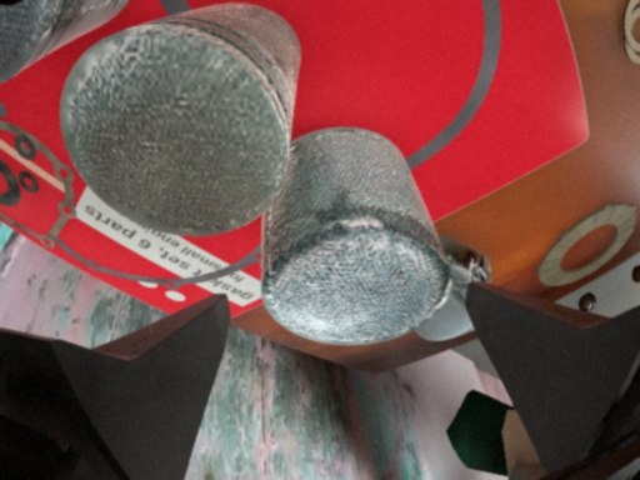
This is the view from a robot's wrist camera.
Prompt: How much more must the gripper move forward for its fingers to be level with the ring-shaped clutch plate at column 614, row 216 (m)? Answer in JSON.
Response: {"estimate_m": 0.065}

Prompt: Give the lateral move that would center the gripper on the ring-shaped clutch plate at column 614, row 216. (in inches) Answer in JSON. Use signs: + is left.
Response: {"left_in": -8.3}

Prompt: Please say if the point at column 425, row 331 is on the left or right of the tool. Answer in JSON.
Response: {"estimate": "right"}

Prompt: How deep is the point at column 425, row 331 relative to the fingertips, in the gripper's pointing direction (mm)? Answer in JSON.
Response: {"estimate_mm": 60}

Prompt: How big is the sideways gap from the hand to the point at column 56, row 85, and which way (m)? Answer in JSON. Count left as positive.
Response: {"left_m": 0.119}

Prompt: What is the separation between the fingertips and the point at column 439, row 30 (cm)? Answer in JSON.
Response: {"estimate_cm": 10.2}

